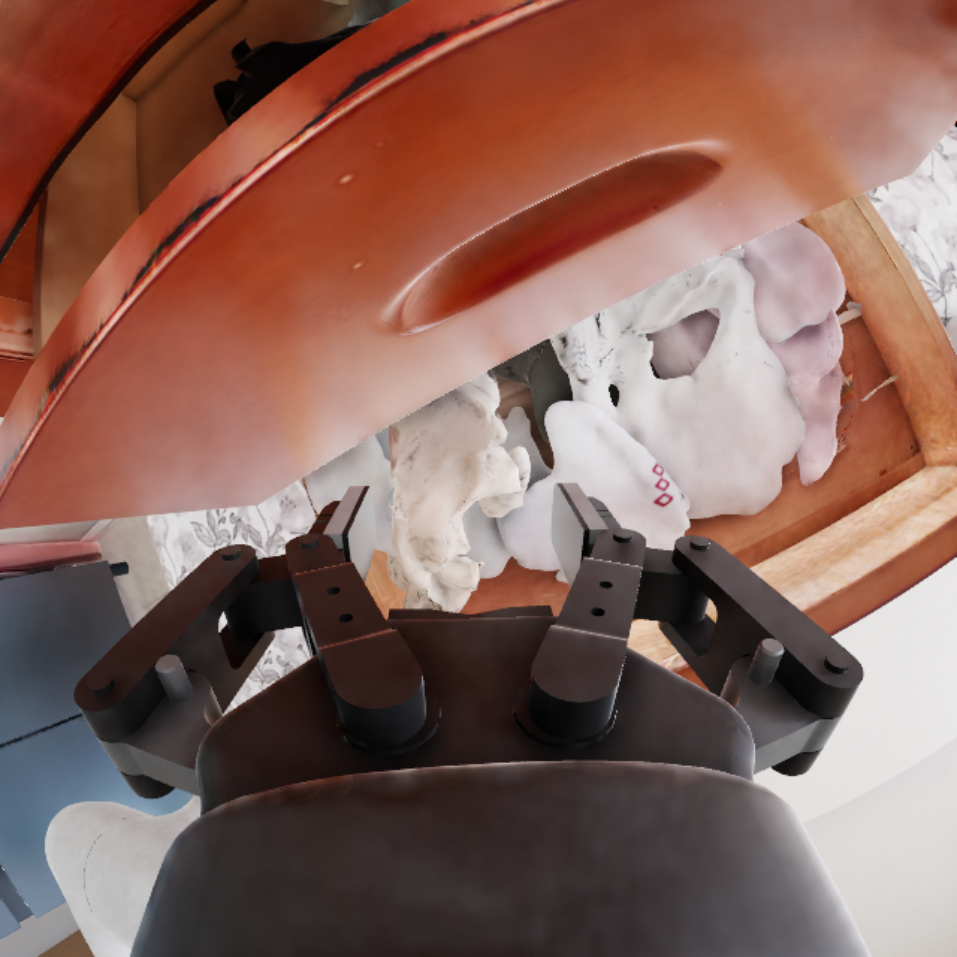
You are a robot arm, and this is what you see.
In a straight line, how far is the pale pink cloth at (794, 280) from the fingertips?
About 22.8 centimeters
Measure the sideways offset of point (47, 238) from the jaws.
Left 18.3 centimeters
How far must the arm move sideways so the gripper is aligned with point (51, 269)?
Left 17.4 centimeters
